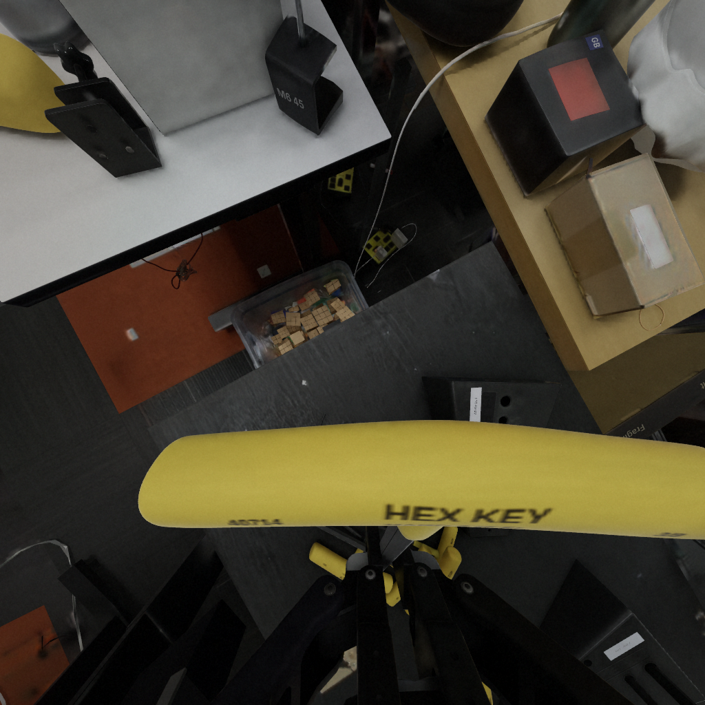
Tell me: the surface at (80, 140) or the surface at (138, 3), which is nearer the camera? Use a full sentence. Between the surface at (80, 140) and the surface at (138, 3), the lens is nearest to the surface at (138, 3).
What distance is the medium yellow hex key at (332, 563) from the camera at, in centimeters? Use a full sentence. In this image, the depth of the medium yellow hex key at (332, 563) is roughly 23.6 cm.
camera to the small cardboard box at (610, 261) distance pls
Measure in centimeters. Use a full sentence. The scene depth at the small cardboard box at (610, 261) is 23.3 cm.
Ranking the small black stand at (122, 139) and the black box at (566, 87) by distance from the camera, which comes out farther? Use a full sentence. Measured from the camera, the farther of the small black stand at (122, 139) and the black box at (566, 87) is the small black stand.
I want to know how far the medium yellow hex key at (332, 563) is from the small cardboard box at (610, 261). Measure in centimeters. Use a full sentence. The actual distance between the medium yellow hex key at (332, 563) and the small cardboard box at (610, 261) is close to 46.1 cm.
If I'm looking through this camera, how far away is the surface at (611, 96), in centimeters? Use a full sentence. In camera coordinates, the surface at (611, 96) has a depth of 22.4 cm.
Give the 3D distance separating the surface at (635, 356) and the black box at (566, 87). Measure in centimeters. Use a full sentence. As the crow flies, the surface at (635, 356) to the black box at (566, 87) is 62.5 cm.
